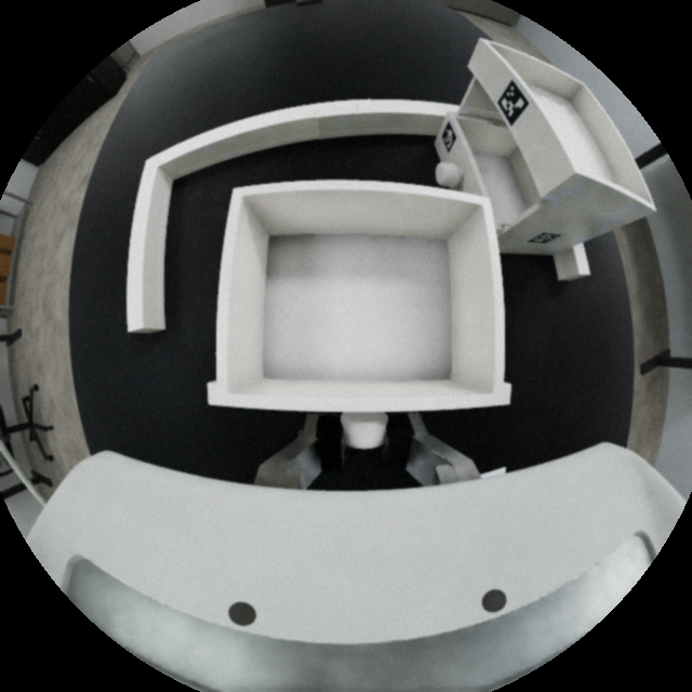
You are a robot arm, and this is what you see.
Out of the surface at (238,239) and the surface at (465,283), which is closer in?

It looks like the surface at (238,239) is nearer.

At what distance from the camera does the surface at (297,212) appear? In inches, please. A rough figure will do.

4 inches from the camera.

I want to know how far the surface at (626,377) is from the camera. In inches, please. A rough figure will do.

I'd say 7 inches.

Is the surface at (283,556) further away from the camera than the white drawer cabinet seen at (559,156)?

no

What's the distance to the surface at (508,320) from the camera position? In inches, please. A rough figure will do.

I'd say 7 inches.

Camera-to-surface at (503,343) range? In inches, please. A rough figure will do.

Its depth is about 3 inches.

